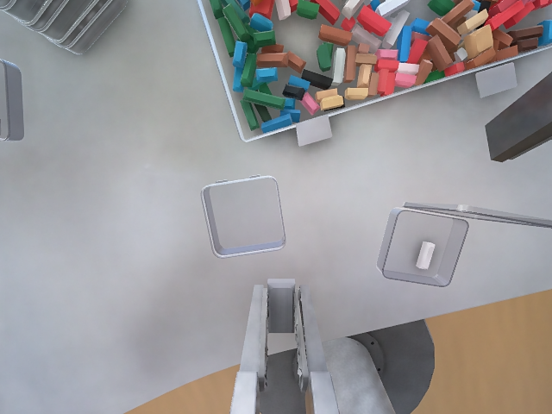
- How far is the small clear plastic box at (407,235) from me, looking through this camera? Tell me briefly.
- 19.2 cm.
- Could you work out the distance between the empty clear small box at (256,228) and the small clear plastic box at (407,235)? Tell me briefly.
- Looks like 12.1 cm.
- Find the distance between the empty clear small box at (256,228) and the camera. Tell me briefly.
- It's about 17.3 cm away.
- Depth of point (409,341) minus depth of point (315,354)? Tell me briefly.
- By about 56.4 cm.
- Point (271,395) to point (351,63), how far? Tell me briefly.
- Close to 83.1 cm.
- What depth would a depth sensor at the camera report for point (508,122)? Tell me briefly.
- Its depth is about 8.3 cm.
- Estimate the true distance between point (409,341) and point (315,354). Tell me briefly.
- About 73.4 cm apart.
